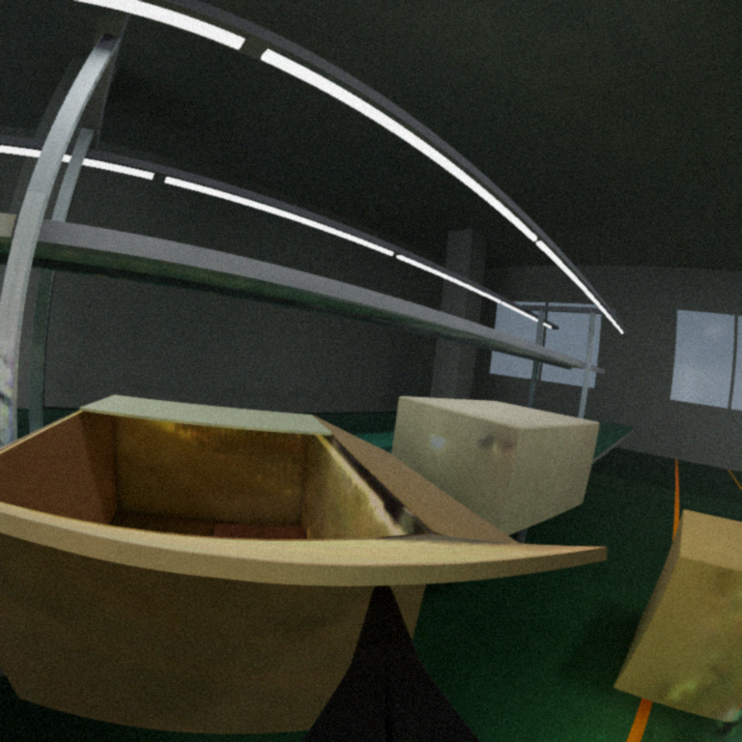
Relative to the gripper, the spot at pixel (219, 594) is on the left.
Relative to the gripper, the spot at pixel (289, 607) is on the left.
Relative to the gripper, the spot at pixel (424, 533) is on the right.
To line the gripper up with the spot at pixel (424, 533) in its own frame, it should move 34 mm right and 101 mm down.
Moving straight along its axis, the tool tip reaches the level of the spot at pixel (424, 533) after 112 mm.
